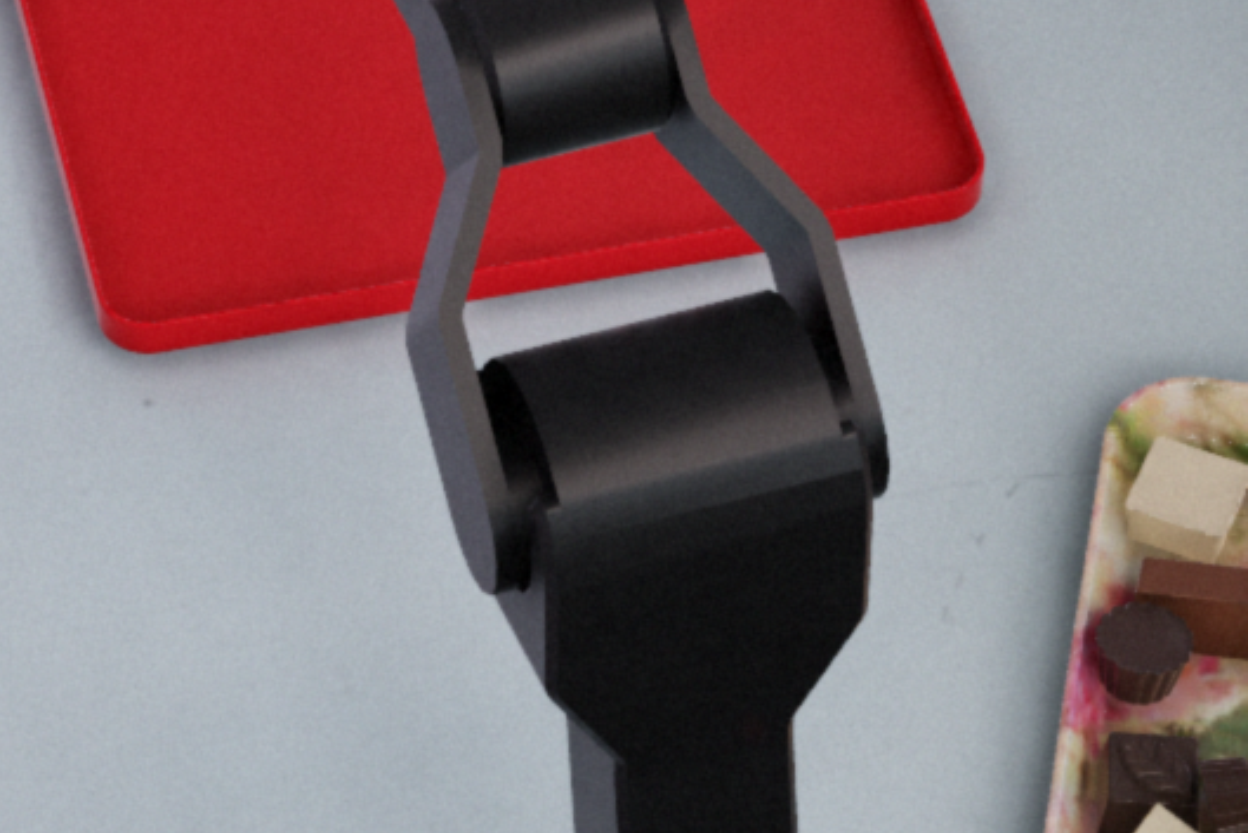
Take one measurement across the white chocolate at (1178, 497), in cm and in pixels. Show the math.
True span ≈ 2.8 cm
Edge pixels: (1135, 483), (1236, 517)
Span in the image = √((1236 - 1135)² + (517 - 483)²) = 107 px
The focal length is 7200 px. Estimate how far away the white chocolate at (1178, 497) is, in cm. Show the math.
Depth = focal length · true span / span in the image = 7200 · 2.8 / 107 = 188.4 cm
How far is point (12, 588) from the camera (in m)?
1.906
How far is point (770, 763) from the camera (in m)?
1.468
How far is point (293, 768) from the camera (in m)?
1.863
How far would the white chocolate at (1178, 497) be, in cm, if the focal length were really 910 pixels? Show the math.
Depth = focal length · true span / span in the image = 910 · 2.8 / 107 = 23.8 cm
